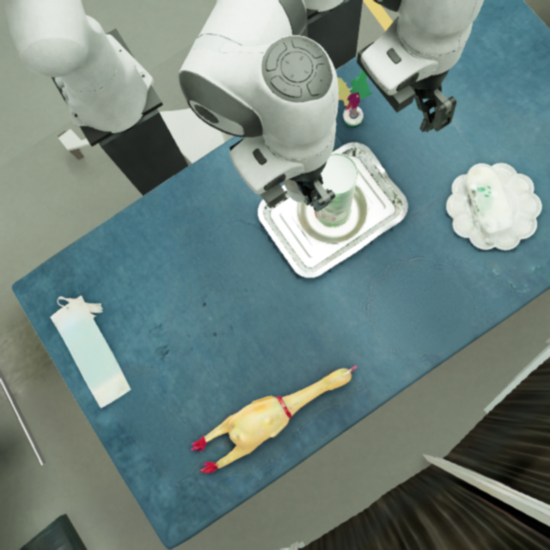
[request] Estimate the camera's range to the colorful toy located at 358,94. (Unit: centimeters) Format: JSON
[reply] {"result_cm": 109.6}
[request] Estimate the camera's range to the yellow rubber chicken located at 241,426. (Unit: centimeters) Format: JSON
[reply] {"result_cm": 103.0}
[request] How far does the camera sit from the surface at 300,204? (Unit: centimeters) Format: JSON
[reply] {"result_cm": 116.1}
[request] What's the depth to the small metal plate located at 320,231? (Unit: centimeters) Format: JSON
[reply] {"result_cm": 115.4}
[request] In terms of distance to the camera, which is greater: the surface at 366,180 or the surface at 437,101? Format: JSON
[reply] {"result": "surface at 366,180"}
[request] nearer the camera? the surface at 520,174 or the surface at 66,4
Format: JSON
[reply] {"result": "surface at 66,4"}
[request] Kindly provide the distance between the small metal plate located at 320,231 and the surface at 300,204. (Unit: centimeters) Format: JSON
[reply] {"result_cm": 6.5}
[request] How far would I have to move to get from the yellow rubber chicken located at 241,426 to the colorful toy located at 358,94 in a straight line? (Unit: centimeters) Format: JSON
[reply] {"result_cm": 63.4}
